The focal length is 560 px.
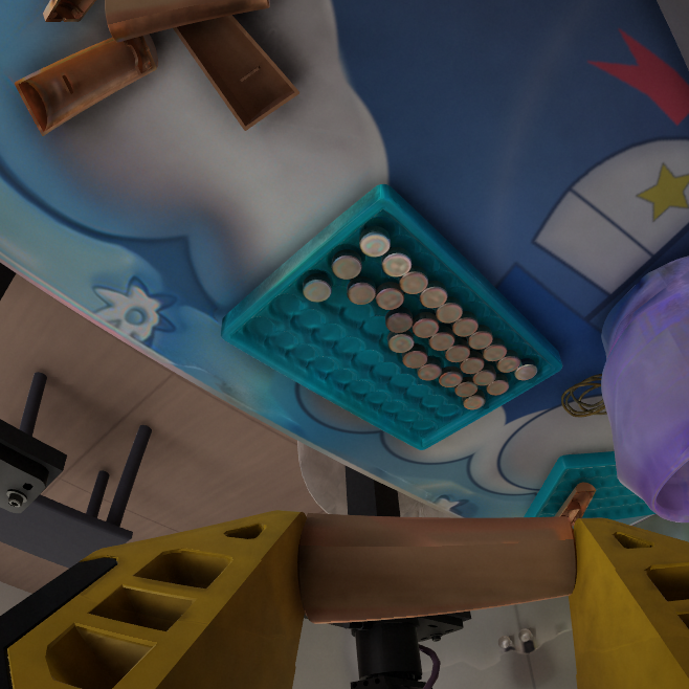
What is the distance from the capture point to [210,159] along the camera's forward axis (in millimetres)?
187

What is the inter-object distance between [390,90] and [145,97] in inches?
3.25

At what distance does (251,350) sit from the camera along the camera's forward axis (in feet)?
0.790

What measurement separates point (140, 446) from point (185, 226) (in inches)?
40.41

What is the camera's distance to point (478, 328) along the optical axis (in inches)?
9.36

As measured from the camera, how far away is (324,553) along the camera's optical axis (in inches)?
3.54

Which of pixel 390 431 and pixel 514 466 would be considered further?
pixel 514 466

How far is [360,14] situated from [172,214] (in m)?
0.100

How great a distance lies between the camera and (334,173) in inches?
7.58

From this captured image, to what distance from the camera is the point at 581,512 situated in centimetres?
35.6

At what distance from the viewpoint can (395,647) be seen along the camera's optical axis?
472mm

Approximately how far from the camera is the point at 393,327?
233 mm

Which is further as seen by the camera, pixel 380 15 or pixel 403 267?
pixel 403 267

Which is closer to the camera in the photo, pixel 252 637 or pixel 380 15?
pixel 252 637

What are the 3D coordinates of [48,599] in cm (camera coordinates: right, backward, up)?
(-3.9, -5.9, -3.1)

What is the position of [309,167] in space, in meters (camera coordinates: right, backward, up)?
(-0.013, -0.191, 0.062)

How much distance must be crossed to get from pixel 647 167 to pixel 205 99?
16.6 centimetres
